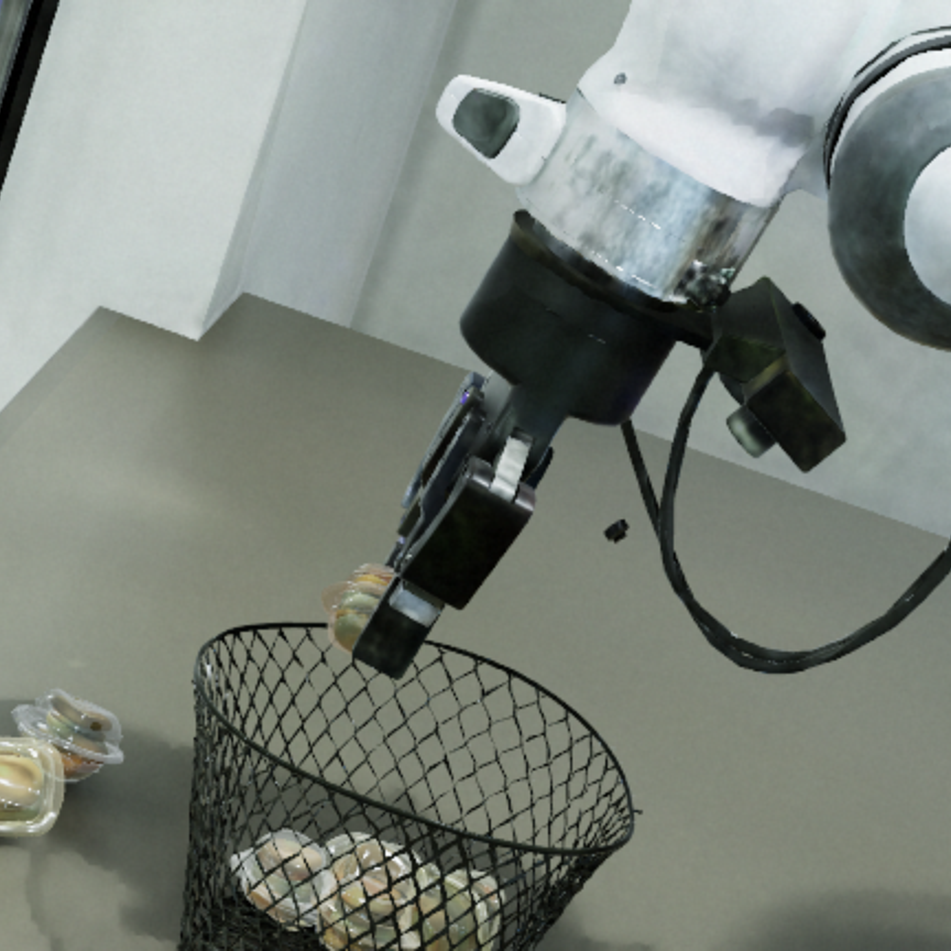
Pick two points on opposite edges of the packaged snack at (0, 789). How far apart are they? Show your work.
Physical size ~ 3.8 cm
Edge pixels: (0, 738), (0, 835)
Size in pixels = 835 - 738 = 97 px
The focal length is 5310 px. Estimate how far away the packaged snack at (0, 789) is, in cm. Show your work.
Distance = focal length * physical size / size in pixels = 5310 * 3.8 / 97 = 208.0 cm
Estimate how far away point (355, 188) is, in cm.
322.7
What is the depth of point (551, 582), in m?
2.581
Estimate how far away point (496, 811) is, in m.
2.267
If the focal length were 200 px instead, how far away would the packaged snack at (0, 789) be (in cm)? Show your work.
Distance = focal length * physical size / size in pixels = 200 * 3.8 / 97 = 7.8 cm
